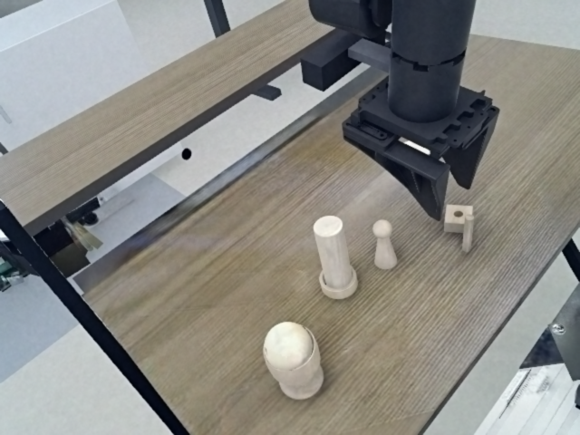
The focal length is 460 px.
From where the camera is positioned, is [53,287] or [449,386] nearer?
[449,386]

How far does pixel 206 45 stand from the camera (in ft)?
2.40

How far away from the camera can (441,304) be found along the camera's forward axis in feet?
1.50

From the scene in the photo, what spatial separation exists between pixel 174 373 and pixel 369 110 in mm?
319

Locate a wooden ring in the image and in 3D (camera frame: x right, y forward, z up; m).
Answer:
(352,285), at (0.066, 0.479, -0.072)

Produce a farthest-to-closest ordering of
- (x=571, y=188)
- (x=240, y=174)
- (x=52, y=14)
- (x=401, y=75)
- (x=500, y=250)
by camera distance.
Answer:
(x=52, y=14)
(x=240, y=174)
(x=571, y=188)
(x=500, y=250)
(x=401, y=75)

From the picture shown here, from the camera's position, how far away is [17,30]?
159.1 cm

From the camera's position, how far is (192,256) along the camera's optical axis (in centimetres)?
58.0

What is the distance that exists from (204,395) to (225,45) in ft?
1.70

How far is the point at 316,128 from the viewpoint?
73.7 cm

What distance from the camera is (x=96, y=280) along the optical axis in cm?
59.1

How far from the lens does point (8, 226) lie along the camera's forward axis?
532 millimetres

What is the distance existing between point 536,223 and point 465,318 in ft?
0.50

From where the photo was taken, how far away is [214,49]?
71.2cm

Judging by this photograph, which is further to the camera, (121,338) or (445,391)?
(121,338)

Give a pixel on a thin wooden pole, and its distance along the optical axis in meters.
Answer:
(468, 244), 0.487 meters

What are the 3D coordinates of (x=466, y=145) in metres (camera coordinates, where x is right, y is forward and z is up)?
(0.147, 0.381, 0.060)

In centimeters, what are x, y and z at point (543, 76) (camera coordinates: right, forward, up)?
(39.2, 70.8, 21.8)

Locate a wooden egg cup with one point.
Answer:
(312, 375)

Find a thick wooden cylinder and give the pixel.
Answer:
(332, 249)

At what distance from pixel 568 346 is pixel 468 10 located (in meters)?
0.30
